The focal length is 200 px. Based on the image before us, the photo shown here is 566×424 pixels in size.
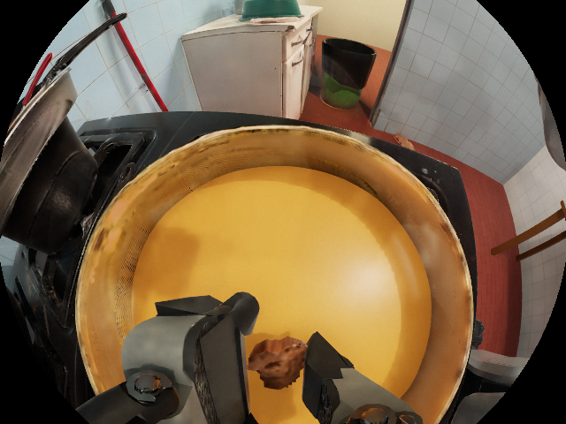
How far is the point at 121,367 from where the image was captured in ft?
0.183

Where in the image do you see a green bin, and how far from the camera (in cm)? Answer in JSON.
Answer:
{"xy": [348, 100], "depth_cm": 142.2}

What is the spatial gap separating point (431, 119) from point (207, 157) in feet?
5.715

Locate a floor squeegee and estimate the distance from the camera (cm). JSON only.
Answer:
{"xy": [139, 66], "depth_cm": 39.4}

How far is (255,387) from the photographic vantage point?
0.248ft

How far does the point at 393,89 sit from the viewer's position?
1.066 metres

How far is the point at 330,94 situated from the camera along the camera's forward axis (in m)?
1.429

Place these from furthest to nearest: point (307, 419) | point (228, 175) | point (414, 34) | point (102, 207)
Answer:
point (414, 34)
point (102, 207)
point (228, 175)
point (307, 419)

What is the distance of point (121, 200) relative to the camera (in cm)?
7.1

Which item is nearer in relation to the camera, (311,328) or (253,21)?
(311,328)

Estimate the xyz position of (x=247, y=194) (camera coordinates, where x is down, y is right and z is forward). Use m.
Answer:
(-0.011, -0.023, 0.126)

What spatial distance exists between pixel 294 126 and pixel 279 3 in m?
0.821

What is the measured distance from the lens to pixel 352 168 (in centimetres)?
11.6

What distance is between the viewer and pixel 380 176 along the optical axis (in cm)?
10.4

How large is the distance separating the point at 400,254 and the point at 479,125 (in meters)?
1.897

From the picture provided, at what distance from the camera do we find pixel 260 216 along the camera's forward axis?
119mm

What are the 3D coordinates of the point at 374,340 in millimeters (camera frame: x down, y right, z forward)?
(72, 51, 86)

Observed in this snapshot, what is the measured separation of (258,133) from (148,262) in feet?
0.343

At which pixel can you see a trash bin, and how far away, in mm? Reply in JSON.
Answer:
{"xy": [353, 62], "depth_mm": 1076}

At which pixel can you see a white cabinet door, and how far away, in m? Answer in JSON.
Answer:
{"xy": [287, 66], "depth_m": 0.631}

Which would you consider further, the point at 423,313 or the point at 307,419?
the point at 423,313
